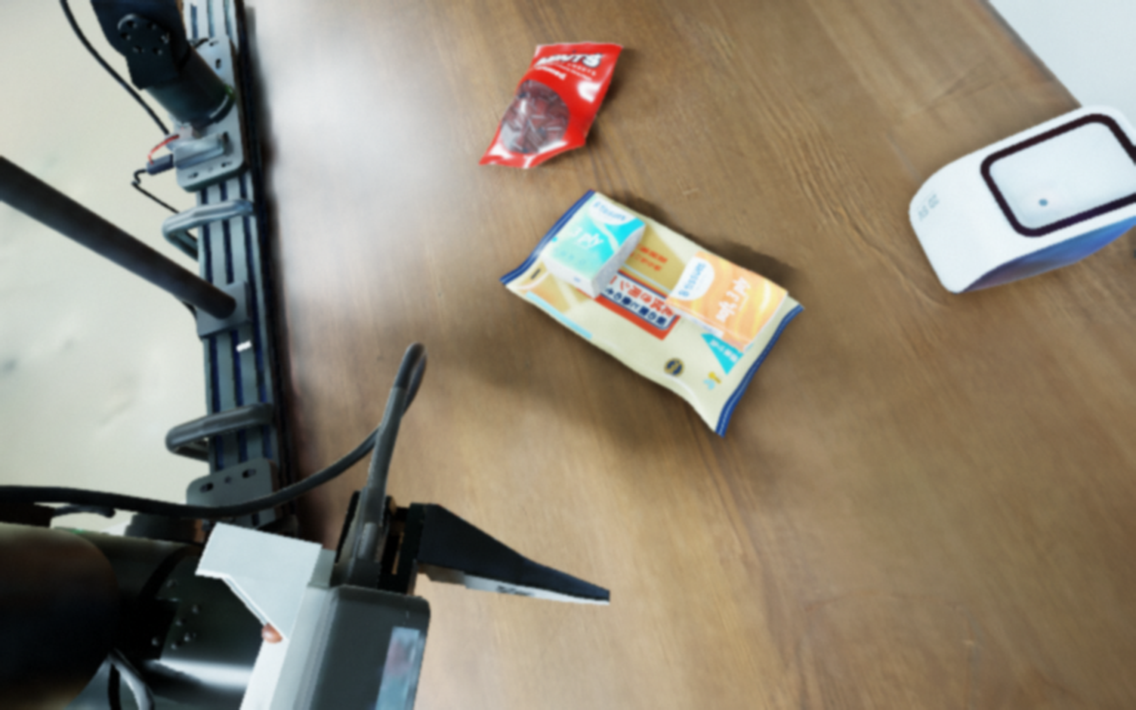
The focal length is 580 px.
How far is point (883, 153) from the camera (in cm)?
51.3
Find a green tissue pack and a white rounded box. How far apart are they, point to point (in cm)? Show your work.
Green tissue pack: pixel (574, 256), depth: about 45.7 cm
White rounded box: pixel (1064, 213), depth: about 42.4 cm
Offset in the image plane: about 35.9 cm
Depth offset = 45.7 - 42.4 = 3.3 cm
Total distance = sqrt(offset in the image plane^2 + depth offset^2) = sqrt(35.9^2 + 3.3^2) = 36.1 cm
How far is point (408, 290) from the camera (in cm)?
53.2
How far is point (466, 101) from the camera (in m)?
0.606
